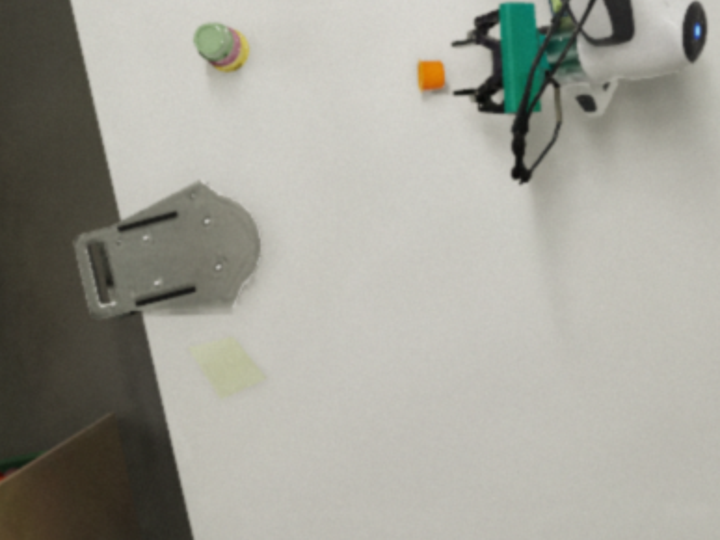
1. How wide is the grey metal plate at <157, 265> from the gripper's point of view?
About 0.5 feet, judging by the image.
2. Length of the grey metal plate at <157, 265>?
About 1.0 feet, I think.
